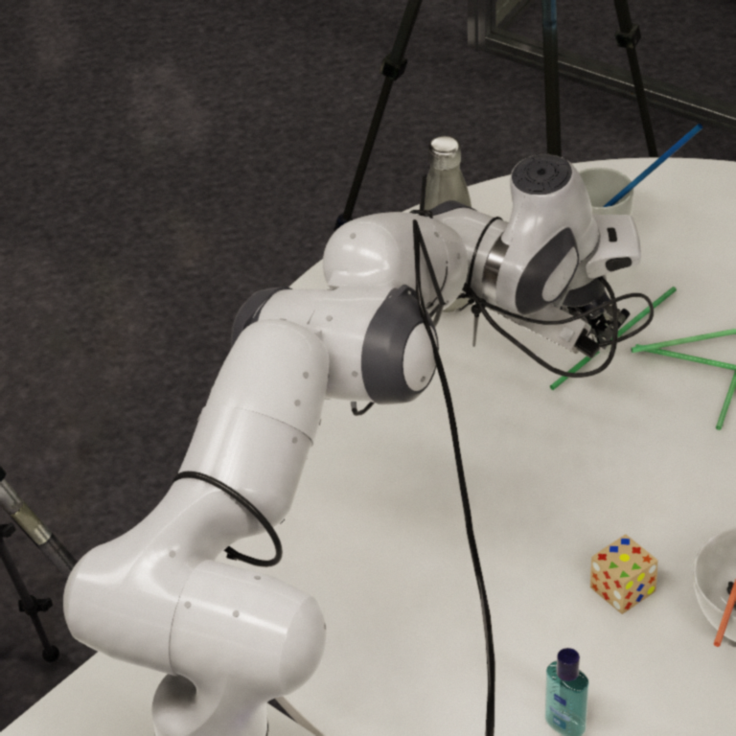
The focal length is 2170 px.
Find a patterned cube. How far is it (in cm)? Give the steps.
Location: (632, 583)
Opposite edges: (598, 552), (649, 595)
Span in pixels = sqrt((649 - 598)^2 + (595 - 552)^2) = 67 px
Real span: about 8.0 cm
Distance = focal length * real span / span in pixels = 2170 * 8.0 / 67 = 259.1 cm
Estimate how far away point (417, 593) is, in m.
2.501
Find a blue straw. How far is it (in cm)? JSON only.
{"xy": [611, 200], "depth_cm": 289.4}
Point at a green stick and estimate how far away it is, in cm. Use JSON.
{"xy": [701, 337], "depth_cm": 278.4}
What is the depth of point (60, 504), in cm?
365.1
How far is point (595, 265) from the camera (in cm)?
256.9
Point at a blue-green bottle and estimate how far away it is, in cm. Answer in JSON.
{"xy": [563, 707], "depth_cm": 230.9}
